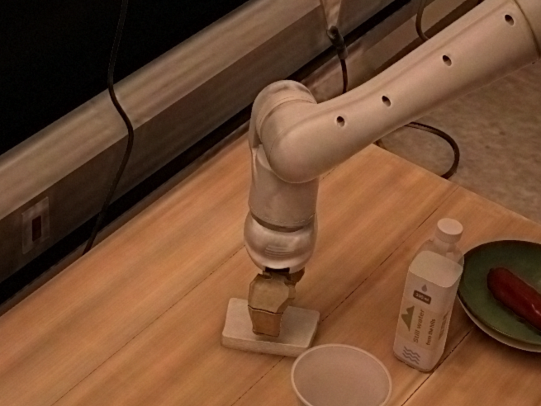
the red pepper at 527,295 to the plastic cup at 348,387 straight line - 1.1 ft
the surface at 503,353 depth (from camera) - 5.4 ft
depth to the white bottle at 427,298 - 5.1 ft
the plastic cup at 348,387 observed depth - 4.9 ft
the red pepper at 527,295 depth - 5.5 ft
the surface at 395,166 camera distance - 6.4 ft
